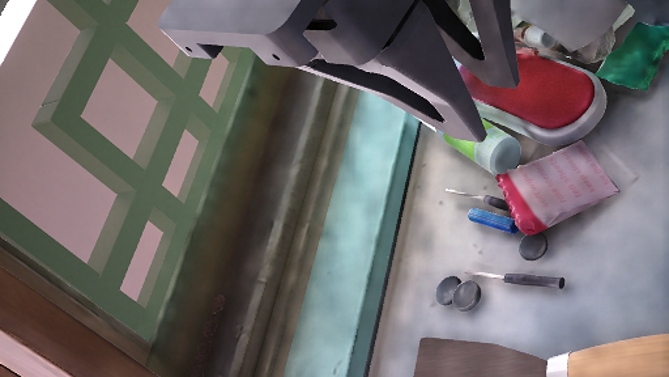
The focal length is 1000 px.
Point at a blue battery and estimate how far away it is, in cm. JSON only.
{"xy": [488, 216], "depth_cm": 68.9}
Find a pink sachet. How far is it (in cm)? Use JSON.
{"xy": [576, 176], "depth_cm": 66.8}
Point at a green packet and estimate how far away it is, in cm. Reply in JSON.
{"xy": [638, 63], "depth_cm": 68.3}
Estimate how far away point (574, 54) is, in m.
0.711
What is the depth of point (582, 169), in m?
0.670
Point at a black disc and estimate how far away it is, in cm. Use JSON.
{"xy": [528, 246], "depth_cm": 65.8}
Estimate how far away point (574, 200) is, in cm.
65.2
